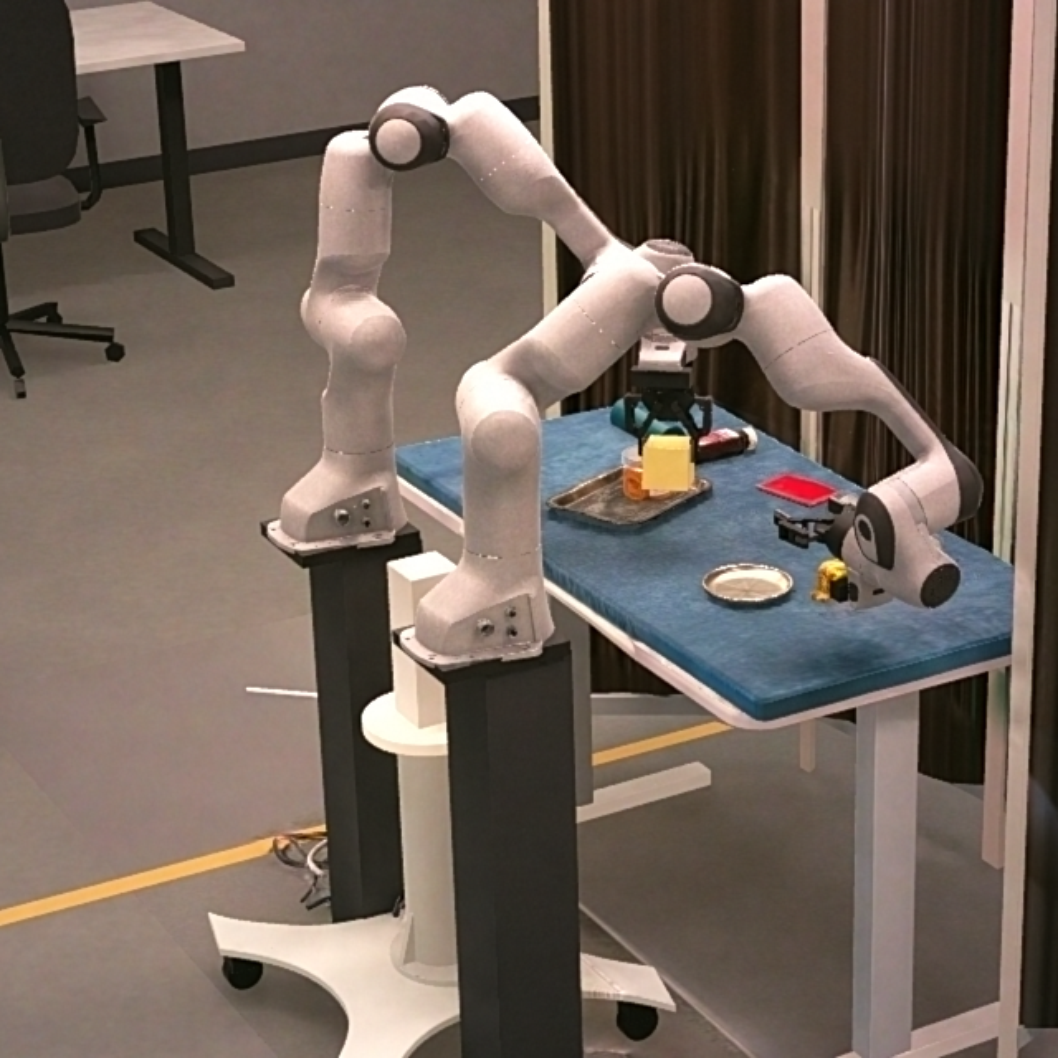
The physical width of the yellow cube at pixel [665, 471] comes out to 0.3 feet.
